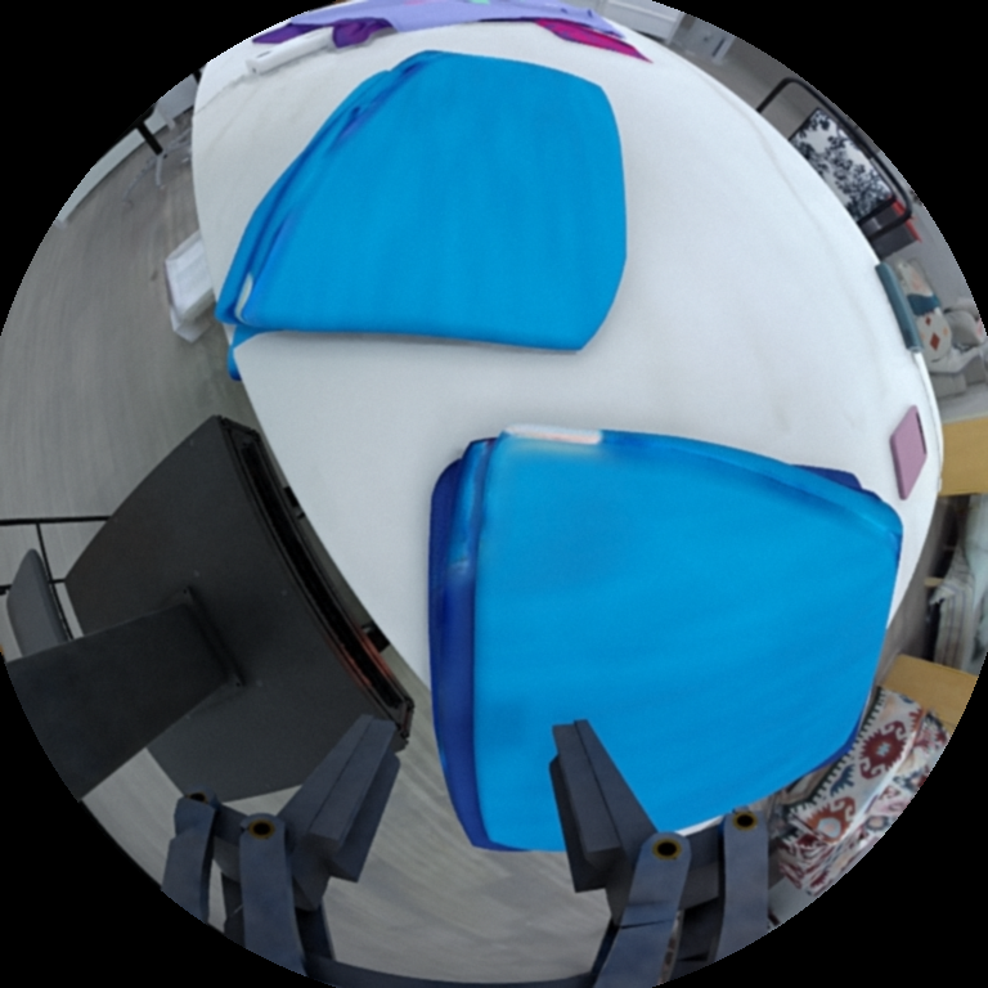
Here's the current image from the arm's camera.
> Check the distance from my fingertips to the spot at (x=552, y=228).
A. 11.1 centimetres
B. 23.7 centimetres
B
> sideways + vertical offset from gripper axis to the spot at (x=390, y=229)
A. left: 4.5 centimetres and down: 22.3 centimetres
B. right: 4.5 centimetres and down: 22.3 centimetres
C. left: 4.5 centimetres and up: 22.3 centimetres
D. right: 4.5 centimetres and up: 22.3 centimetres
C
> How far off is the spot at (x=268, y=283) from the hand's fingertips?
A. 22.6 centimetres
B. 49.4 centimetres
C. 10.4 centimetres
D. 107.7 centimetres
A
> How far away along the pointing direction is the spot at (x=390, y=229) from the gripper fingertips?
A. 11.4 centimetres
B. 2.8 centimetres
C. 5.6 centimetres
B
